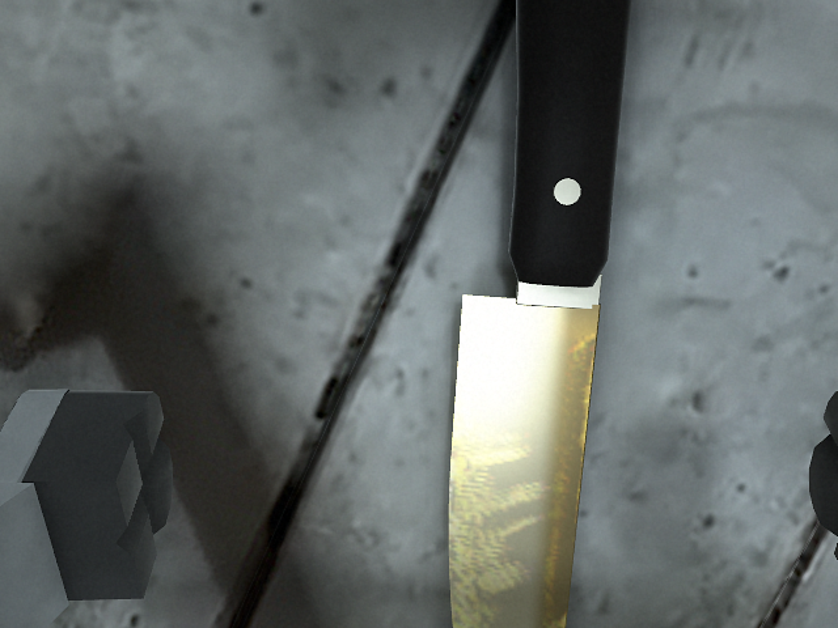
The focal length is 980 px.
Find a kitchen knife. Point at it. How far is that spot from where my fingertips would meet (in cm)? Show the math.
Where the fingertips would meet: pixel (492, 426), depth ≈ 11.8 cm
Kitchen knife: pixel (529, 359), depth ≈ 15.8 cm
Ahead = object depth − fingertip depth = 15.8 − 11.8 = 4.0 cm
Right of the fingertips ≈ 0.9 cm
Down from the fingertips ≈ -0.6 cm
Straight-line distance = √(ahead² + right² + down²) = √(4.0² + 0.9² + (-0.6)²) = 4.1 cm
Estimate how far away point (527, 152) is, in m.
0.147
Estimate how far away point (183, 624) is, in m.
0.172
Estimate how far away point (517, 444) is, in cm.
16.1
